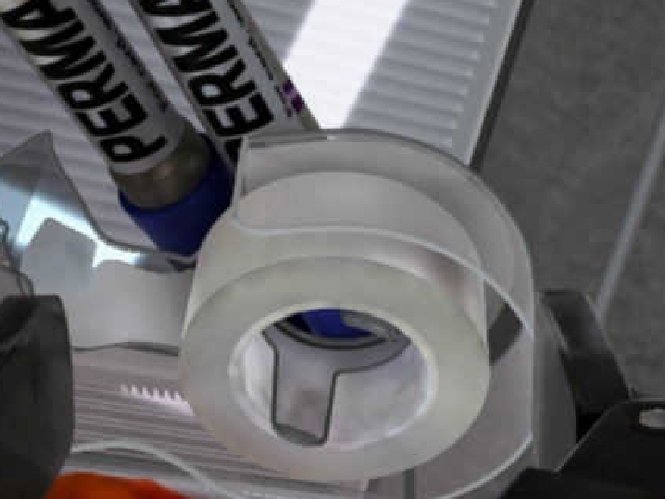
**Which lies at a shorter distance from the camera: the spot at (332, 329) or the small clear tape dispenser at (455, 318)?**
the small clear tape dispenser at (455, 318)

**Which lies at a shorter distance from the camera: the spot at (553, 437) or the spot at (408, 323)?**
the spot at (553, 437)

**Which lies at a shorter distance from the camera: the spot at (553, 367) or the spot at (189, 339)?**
the spot at (553, 367)

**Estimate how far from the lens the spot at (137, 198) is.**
approx. 193 mm

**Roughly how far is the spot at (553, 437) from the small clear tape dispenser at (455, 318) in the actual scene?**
approx. 30 mm

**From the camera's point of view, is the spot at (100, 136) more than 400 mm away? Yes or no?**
no

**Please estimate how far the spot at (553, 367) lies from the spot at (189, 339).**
approx. 54 mm

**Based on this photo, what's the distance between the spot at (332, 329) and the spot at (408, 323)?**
approx. 32 mm

